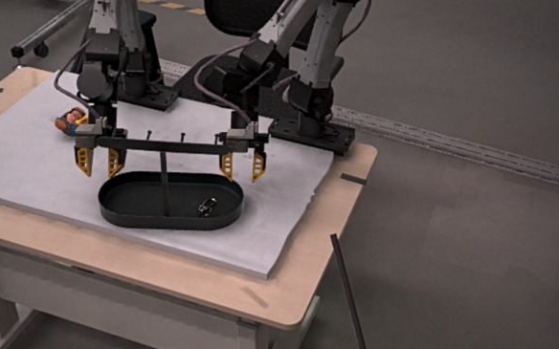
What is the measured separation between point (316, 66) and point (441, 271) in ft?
3.240

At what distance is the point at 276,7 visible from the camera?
2.347m

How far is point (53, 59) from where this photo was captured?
3293mm

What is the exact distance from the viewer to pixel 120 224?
148.1 centimetres

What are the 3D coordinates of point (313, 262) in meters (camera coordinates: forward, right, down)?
(1.454, 0.067, 0.173)

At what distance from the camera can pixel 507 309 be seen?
219.7 centimetres

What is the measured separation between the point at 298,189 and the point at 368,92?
1.640 meters

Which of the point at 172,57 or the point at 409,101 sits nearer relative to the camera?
the point at 409,101

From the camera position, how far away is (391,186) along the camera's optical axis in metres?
2.647

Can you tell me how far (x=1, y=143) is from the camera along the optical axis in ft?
5.573

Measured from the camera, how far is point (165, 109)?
1.829m

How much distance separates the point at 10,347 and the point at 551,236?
5.640ft

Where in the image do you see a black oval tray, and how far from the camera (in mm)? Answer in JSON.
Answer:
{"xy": [135, 202], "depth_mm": 1545}

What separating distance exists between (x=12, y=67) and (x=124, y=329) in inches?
72.92

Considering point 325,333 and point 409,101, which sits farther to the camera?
point 409,101

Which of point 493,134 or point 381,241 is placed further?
point 493,134

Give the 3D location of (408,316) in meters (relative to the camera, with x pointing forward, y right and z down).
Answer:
(2.162, 0.376, 0.417)

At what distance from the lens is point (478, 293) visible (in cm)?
224.6
